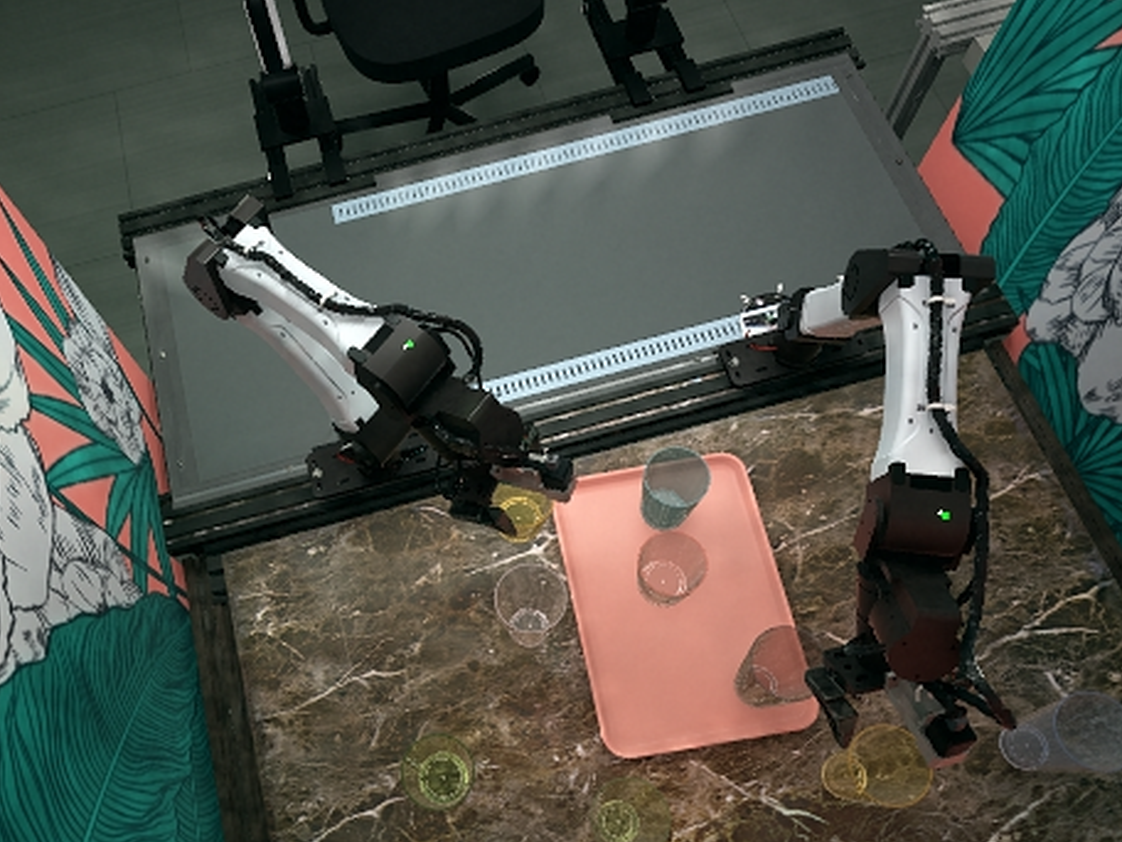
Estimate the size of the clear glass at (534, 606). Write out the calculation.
Actual size ≈ 9.1 cm
Endpoints: (514, 566), (549, 634)
Size in pixels = √((549 − 514)² + (634 − 566)²) = 76 px
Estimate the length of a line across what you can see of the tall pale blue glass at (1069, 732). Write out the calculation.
Actual size ≈ 8.4 cm
Endpoints: (1069, 694), (1069, 772)
Size in pixels = 772 − 694 = 78 px
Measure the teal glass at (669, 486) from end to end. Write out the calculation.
Actual size ≈ 10.7 cm
Endpoints: (642, 514), (700, 455)
Size in pixels = √((700 − 642)² + (514 − 455)²) = 83 px
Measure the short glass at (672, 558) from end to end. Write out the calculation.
Actual size ≈ 9.3 cm
Endpoints: (672, 529), (672, 605)
Size in pixels = 605 − 529 = 76 px
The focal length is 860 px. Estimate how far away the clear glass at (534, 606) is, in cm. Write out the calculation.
Depth = focal length × actual size / size in pixels = 860 × 9.1 / 76 = 103.0 cm
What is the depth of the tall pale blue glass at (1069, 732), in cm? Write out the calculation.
Depth = focal length × actual size / size in pixels = 860 × 8.4 / 78 = 92.6 cm
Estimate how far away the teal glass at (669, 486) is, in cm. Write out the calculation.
Depth = focal length × actual size / size in pixels = 860 × 10.7 / 83 = 110.9 cm
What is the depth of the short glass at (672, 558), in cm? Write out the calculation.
Depth = focal length × actual size / size in pixels = 860 × 9.3 / 76 = 105.2 cm
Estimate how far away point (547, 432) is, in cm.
121.8
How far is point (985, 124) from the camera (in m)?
1.189
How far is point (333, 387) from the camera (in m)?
1.025
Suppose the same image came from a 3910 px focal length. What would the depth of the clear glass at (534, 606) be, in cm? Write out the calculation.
Depth = focal length × actual size / size in pixels = 3910 × 9.1 / 76 = 468.2 cm
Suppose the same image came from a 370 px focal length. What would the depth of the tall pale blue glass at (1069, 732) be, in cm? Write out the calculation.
Depth = focal length × actual size / size in pixels = 370 × 8.4 / 78 = 39.8 cm
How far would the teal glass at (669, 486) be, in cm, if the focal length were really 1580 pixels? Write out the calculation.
Depth = focal length × actual size / size in pixels = 1580 × 10.7 / 83 = 203.7 cm
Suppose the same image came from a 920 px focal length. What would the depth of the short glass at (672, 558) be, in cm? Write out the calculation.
Depth = focal length × actual size / size in pixels = 920 × 9.3 / 76 = 112.6 cm
